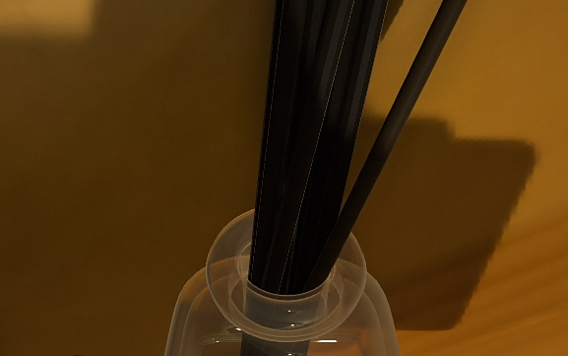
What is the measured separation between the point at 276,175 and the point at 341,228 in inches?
0.55

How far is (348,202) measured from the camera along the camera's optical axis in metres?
0.075

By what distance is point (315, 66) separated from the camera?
0.067m

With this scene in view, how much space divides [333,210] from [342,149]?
0.011m

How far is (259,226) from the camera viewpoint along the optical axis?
0.080 metres

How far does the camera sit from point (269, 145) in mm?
73

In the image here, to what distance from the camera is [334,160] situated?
7.5cm

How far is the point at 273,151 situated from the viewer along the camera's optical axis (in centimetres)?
7.3

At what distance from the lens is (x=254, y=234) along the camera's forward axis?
8.4 cm

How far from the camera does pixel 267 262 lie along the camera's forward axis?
81 millimetres

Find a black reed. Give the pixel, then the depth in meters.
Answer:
(291,9), 0.064 meters

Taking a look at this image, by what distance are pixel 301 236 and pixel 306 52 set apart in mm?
34

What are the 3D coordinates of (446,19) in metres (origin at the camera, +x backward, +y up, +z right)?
(-0.063, 0.022, 0.022)

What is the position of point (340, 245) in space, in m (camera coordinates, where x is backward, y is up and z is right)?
(-0.077, -0.011, 0.009)
